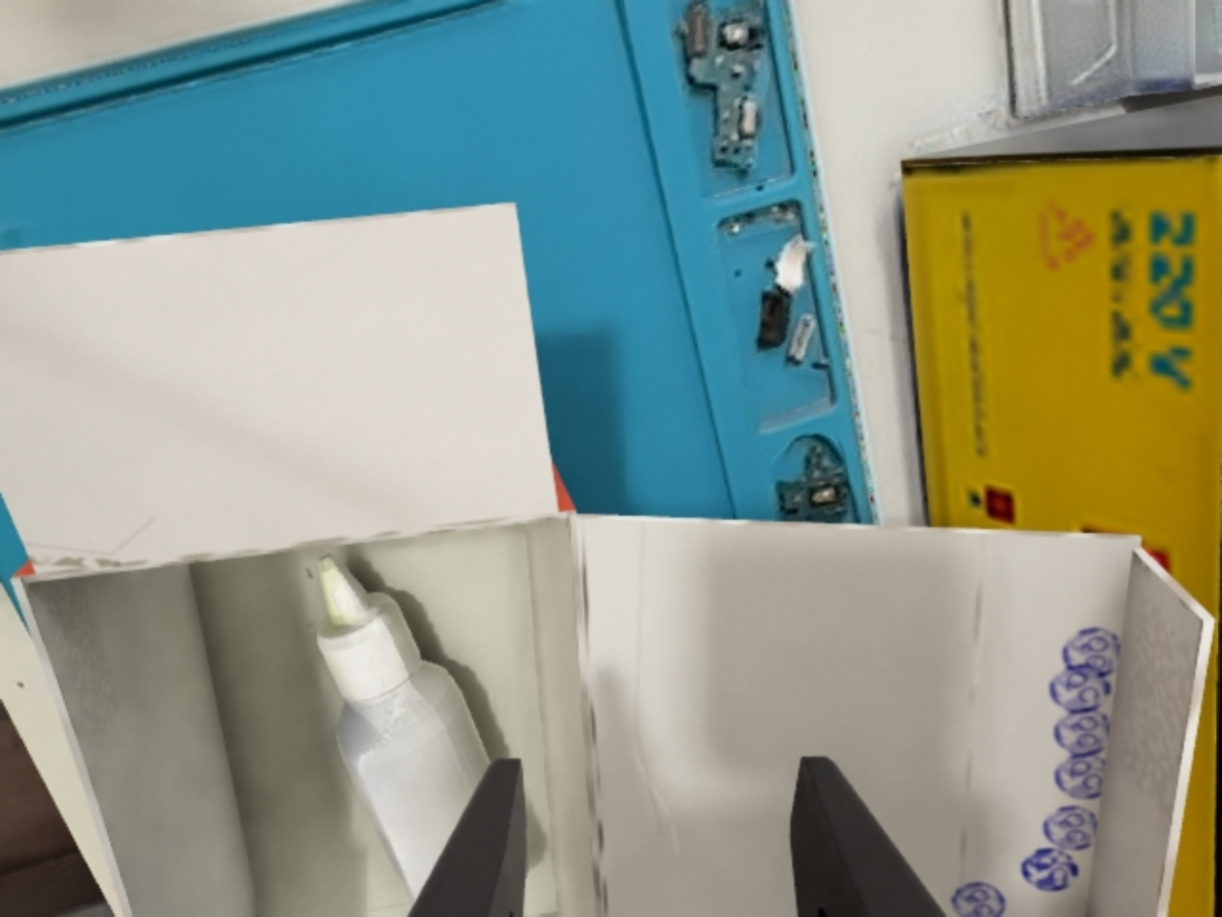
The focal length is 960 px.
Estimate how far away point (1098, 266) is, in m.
0.212
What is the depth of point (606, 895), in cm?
19.3
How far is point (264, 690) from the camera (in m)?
0.268
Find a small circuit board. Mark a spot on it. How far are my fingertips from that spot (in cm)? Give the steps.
Where the fingertips would meet: pixel (660, 789), depth ~ 11.0 cm
Small circuit board: pixel (737, 56), depth ~ 24.2 cm
Ahead = object depth - fingertip depth = 24.2 - 11.0 = 13.2 cm
Right of the fingertips ~ 2.6 cm
Down from the fingertips ~ -13.9 cm
Distance = sqrt(ahead**2 + right**2 + down**2) = sqrt(13.2**2 + 2.6**2 + (-13.9)**2) = 19.3 cm
